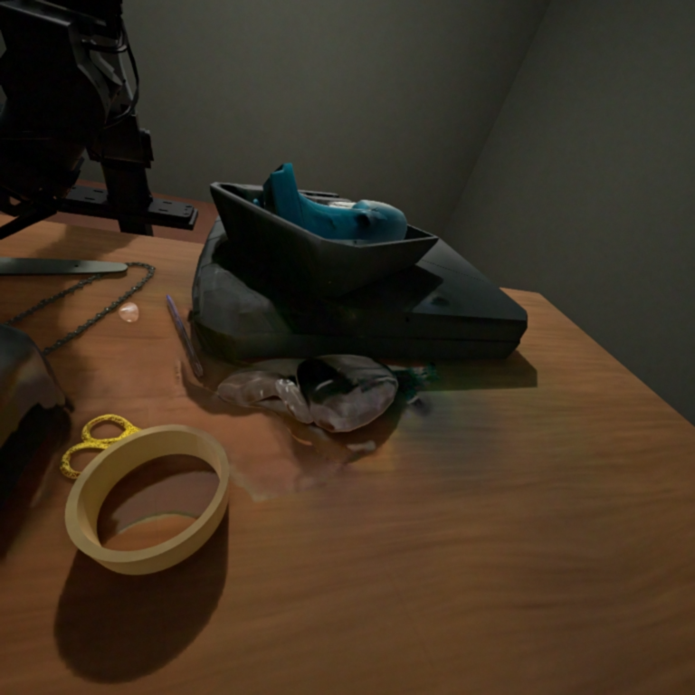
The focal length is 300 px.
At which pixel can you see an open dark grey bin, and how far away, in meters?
[348, 266], 0.316 meters

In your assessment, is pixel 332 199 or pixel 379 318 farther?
pixel 332 199

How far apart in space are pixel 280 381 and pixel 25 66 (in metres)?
0.291

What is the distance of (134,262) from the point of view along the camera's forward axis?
1.373ft

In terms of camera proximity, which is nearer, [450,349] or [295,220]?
[295,220]

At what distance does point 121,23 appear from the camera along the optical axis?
26.1cm

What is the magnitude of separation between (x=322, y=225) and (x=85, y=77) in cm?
22.9

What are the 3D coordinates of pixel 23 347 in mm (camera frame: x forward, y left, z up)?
(192, 209, 0)

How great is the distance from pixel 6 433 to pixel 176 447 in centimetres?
9.4

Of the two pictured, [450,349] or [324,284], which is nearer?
[324,284]

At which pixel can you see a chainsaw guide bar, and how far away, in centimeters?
(69, 267), 37.4 centimeters

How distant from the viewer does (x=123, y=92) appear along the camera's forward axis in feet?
1.382

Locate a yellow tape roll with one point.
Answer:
[80, 506]

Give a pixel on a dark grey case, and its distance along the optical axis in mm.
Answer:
(420, 296), 414 mm

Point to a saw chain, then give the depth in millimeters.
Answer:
(59, 341), 295 millimeters

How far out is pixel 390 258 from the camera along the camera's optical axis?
1.256 ft

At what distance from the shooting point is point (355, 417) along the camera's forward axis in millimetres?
285

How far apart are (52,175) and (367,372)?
36.4 cm

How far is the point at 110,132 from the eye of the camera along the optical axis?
0.438m

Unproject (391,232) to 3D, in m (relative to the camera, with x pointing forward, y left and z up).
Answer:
(0.447, -0.066, 0.174)

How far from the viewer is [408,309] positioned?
37.8cm

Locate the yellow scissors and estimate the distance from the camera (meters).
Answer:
(85,432), 0.239 meters

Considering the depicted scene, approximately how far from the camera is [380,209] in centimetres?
44.1
